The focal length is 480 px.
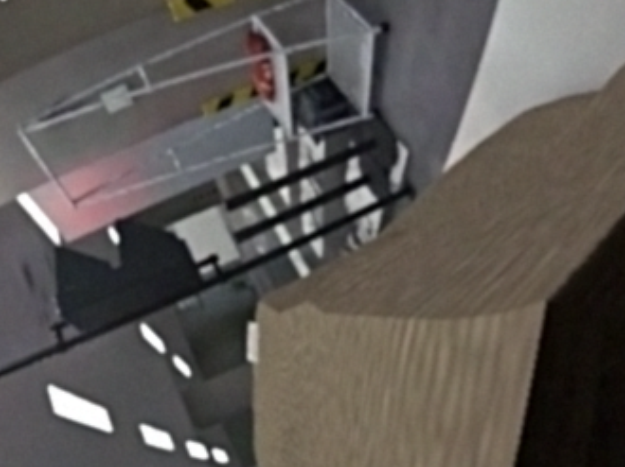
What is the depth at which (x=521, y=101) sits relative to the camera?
0.36 meters

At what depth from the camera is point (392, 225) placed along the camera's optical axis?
0.927 ft

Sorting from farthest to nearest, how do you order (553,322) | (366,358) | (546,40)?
(546,40) > (366,358) > (553,322)

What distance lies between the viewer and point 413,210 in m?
0.28

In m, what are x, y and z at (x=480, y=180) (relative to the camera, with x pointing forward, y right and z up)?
(0.252, 0.092, 0.028)

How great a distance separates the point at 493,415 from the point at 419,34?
190.5cm

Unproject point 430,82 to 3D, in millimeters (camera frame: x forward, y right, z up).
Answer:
(1805, 481, 593)

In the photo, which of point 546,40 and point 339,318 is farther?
point 546,40

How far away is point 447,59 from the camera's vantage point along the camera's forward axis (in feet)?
5.36

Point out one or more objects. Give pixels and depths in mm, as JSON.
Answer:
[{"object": "rack", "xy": [281, 55], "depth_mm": 1812}]

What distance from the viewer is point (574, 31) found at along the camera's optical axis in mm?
273

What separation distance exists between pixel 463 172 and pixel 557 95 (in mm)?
121

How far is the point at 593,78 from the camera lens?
27.9cm

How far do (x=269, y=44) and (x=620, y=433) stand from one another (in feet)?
6.69

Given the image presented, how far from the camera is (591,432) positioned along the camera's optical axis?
0.02 m

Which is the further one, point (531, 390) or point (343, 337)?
point (343, 337)

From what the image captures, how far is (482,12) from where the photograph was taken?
1344 millimetres
